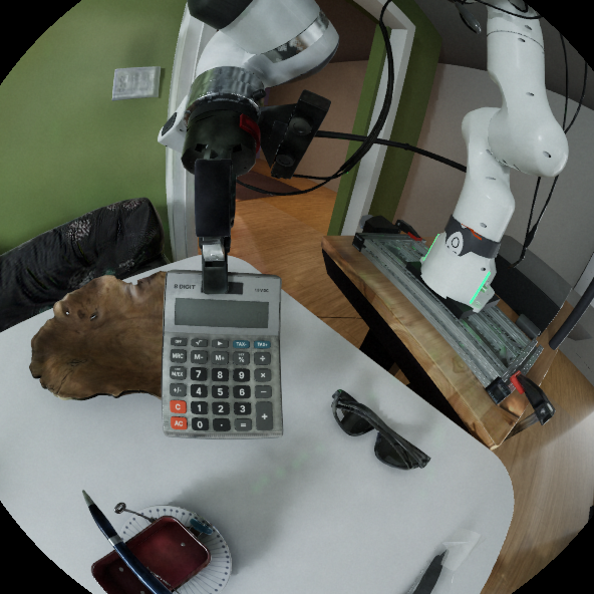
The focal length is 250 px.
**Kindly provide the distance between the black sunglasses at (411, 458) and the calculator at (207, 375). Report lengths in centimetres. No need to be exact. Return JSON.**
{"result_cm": 24}

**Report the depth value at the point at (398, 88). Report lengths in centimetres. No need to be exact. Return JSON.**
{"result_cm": 126}

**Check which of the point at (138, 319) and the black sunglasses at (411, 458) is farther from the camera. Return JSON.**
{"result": "point at (138, 319)"}

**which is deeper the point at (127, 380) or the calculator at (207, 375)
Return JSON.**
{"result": "point at (127, 380)"}

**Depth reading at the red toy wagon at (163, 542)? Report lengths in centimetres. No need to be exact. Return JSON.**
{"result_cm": 11}

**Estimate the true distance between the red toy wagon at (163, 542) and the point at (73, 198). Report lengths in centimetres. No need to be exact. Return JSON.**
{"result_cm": 101}

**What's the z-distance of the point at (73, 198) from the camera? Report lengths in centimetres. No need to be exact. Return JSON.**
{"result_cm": 61}

